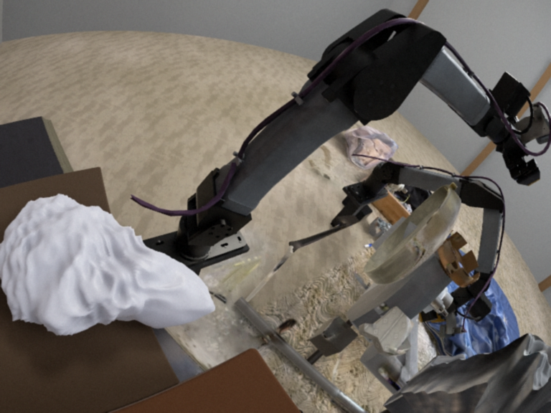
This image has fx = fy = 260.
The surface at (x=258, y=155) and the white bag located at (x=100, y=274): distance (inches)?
8 inches
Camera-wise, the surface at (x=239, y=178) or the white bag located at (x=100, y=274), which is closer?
the white bag located at (x=100, y=274)
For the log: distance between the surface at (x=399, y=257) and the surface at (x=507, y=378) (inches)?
11 inches
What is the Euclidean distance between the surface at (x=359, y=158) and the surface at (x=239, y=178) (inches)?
46 inches
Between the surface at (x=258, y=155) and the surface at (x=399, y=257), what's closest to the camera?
the surface at (x=258, y=155)
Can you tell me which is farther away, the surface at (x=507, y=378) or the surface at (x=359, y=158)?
the surface at (x=359, y=158)
